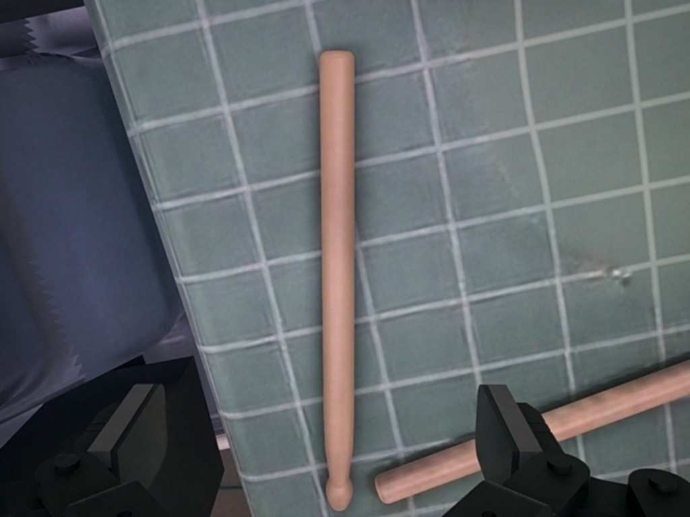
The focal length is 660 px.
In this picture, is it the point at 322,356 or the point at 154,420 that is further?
the point at 322,356

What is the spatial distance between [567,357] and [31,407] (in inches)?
15.13

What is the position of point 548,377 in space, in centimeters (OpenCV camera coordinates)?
(10.7, 6.3, 34.5)

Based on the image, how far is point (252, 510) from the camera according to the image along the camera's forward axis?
373mm

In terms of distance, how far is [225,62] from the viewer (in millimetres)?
306

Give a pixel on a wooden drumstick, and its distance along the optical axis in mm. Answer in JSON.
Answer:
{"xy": [330, 64], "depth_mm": 291}

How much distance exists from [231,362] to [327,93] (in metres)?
0.146

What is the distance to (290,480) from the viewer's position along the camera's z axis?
360mm

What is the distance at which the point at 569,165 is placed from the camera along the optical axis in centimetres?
31.8

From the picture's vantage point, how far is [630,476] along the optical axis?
0.131m

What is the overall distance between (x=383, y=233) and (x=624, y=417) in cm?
15.6

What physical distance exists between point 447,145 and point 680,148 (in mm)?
113

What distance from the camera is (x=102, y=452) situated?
0.465 ft

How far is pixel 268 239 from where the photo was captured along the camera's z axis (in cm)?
32.7

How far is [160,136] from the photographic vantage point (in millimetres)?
314

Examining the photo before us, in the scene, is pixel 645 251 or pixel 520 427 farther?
pixel 645 251

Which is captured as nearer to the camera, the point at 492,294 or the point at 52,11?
the point at 492,294

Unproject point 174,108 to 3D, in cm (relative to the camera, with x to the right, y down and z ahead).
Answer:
(-8.1, -7.1, 31.1)
